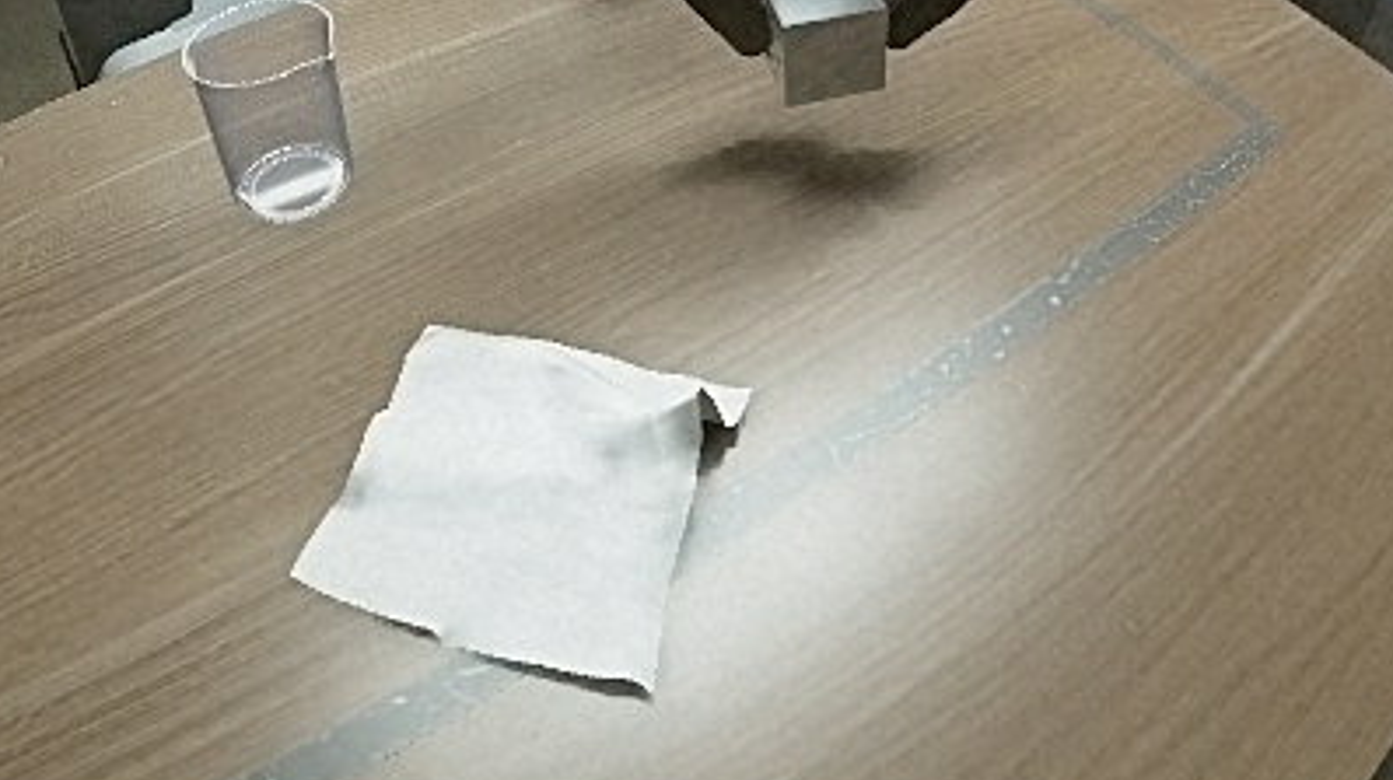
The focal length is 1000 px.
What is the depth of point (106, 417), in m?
0.396
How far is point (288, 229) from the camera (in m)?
0.480
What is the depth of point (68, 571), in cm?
34.4
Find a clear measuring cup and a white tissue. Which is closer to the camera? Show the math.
Clear measuring cup: pixel (278, 166), depth ~ 44.9 cm
White tissue: pixel (523, 536), depth ~ 36.6 cm
Comparison: 36.6 < 44.9
Closer: white tissue
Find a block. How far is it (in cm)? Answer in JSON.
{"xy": [813, 61], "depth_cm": 47.2}
